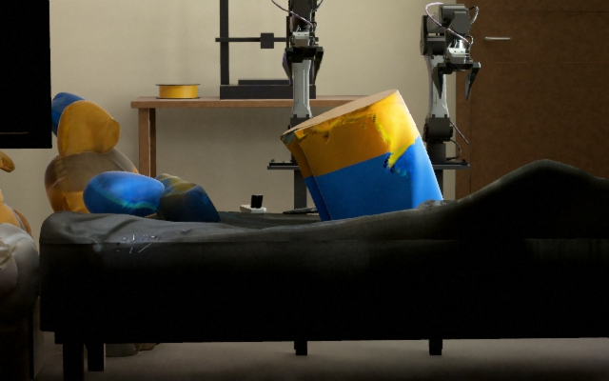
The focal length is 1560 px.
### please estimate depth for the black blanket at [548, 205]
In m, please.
4.11 m

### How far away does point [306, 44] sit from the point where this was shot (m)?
4.56 m

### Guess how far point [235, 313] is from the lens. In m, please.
4.11 m

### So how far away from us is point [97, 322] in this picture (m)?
4.10 m

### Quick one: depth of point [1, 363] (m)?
4.30 m

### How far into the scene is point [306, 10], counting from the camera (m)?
4.60 m

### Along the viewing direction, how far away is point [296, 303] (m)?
4.13 m

